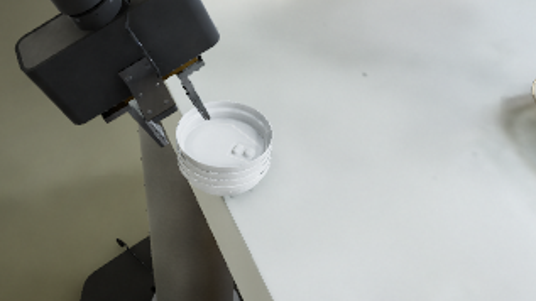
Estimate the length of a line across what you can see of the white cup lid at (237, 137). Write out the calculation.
True size ~ 9.3 cm
Edges: (175, 137), (272, 137)
Size in the image = 272 - 175 = 97 px
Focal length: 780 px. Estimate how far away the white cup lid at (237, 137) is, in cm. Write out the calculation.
Depth = focal length * true size / size in the image = 780 * 9.3 / 97 = 74.8 cm
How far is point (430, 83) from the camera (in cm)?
88.8
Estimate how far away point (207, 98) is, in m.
0.86
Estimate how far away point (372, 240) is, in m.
0.73
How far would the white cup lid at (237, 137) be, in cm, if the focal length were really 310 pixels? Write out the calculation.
Depth = focal length * true size / size in the image = 310 * 9.3 / 97 = 29.7 cm
